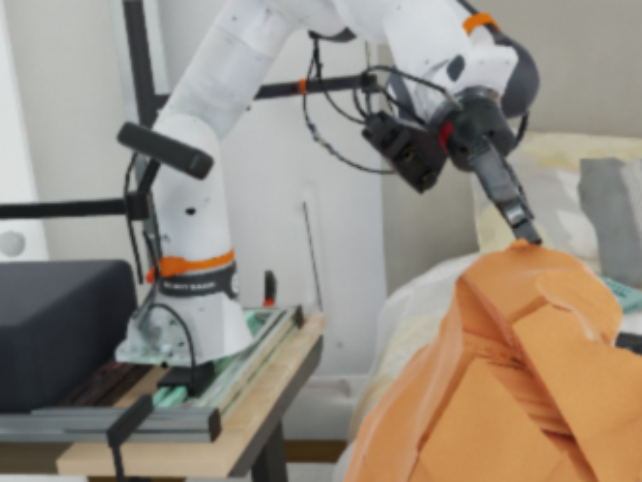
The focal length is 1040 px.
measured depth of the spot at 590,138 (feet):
8.2
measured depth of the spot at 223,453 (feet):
4.9
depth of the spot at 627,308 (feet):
6.6
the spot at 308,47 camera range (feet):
9.4
